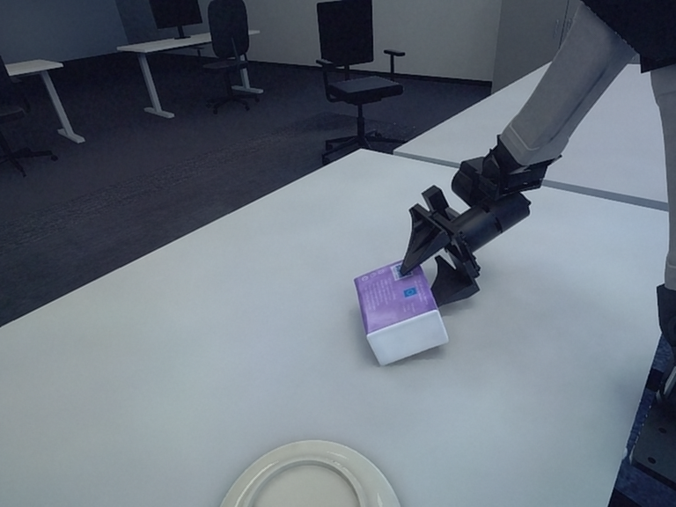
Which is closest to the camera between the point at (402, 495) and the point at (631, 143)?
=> Closer: the point at (402, 495)
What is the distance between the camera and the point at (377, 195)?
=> Somewhere near 963 mm.
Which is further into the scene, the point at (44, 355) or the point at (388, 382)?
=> That's the point at (44, 355).
